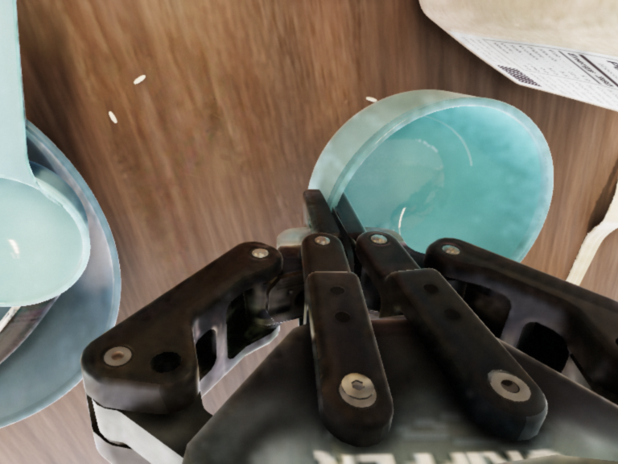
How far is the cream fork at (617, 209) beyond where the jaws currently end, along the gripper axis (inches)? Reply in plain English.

Measured along the approach axis, the fingertips are short of the cream fork at (617, 209) by 4.0in.

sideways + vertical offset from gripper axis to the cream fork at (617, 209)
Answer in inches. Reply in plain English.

To line the gripper up with the cream fork at (617, 209) in its own frame, it should move 8.4in right and 1.9in down.

